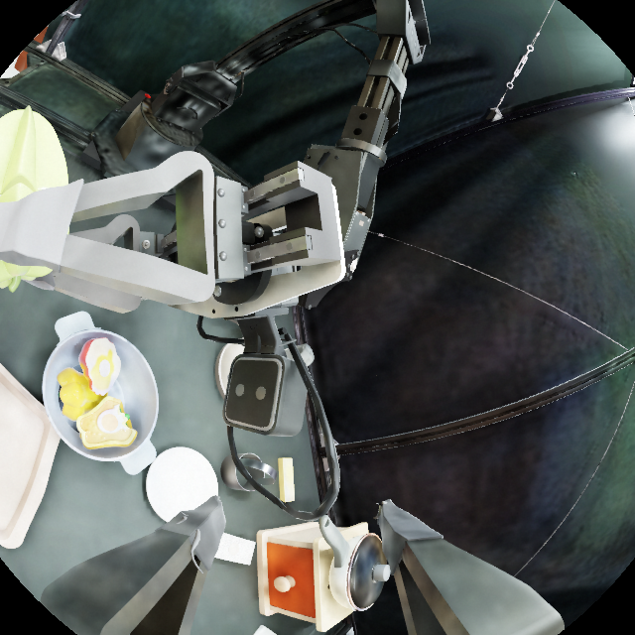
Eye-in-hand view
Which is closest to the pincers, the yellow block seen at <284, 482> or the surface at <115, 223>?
the surface at <115, 223>
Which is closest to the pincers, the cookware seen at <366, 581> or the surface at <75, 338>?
the surface at <75, 338>
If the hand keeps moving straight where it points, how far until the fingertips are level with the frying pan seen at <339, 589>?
5.9cm
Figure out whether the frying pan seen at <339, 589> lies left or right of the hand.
right
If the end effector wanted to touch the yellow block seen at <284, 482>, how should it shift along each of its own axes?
4.6cm left, then 25.9cm down, then 24.4cm forward
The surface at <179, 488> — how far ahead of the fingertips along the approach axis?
12.7cm
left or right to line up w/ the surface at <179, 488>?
left
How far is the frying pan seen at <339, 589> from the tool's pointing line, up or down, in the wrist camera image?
27.0cm down
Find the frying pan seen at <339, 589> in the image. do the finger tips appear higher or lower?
higher
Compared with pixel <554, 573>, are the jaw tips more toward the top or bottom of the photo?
top
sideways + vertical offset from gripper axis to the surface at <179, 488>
15.5cm left, then 16.2cm down
